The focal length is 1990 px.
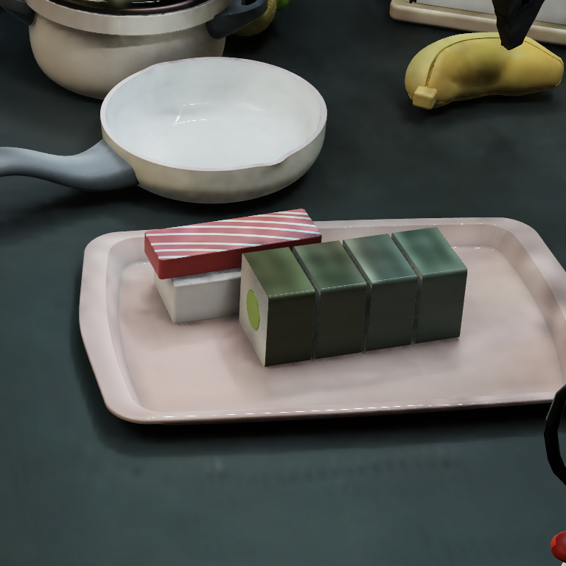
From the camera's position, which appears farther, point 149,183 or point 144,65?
point 144,65

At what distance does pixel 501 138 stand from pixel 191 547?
1.219 ft

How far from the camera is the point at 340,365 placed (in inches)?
34.47

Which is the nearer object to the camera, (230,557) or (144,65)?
(230,557)

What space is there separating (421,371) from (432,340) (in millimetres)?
23

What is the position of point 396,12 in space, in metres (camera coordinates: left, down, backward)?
(-0.067, -0.159, -1.167)

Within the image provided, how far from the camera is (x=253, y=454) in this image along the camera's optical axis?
0.82m

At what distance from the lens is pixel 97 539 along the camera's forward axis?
775 millimetres

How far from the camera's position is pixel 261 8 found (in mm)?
1074

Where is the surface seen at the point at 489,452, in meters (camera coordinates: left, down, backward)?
(-0.087, 0.071, -0.833)

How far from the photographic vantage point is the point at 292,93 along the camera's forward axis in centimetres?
103.9

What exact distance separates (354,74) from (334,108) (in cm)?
4.3

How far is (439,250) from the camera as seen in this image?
88.8 cm

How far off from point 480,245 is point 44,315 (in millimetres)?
216

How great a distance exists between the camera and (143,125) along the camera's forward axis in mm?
1037

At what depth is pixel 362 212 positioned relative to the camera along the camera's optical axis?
0.99 metres

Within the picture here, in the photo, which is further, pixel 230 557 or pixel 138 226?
pixel 138 226

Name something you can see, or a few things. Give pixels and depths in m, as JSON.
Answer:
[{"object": "toy frying pan", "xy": [204, 105], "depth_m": 1.055}, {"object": "green sushi slice", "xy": [287, 304], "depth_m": 0.855}, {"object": "toy banana", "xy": [490, 74], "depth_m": 1.076}]
